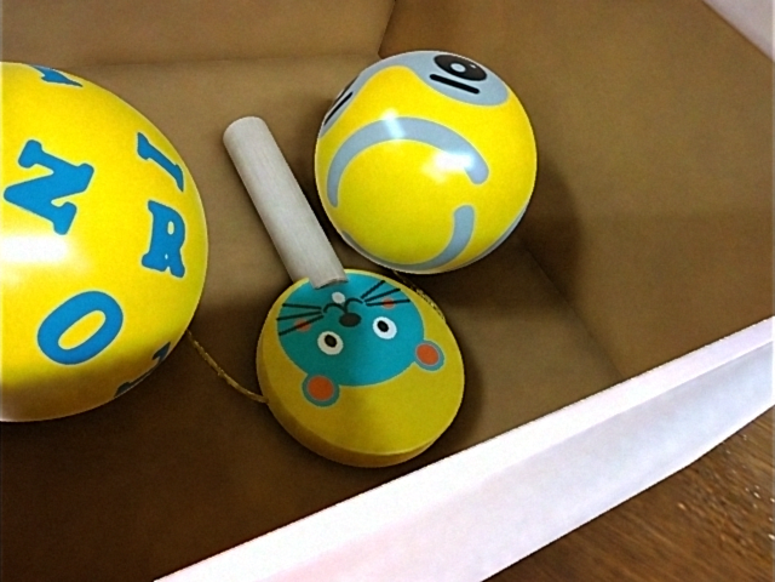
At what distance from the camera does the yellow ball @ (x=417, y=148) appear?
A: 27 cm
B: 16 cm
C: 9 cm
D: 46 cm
B
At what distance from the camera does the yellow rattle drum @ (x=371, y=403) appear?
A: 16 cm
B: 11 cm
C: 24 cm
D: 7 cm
A
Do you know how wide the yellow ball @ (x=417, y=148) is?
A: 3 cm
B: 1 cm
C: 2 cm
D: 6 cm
D
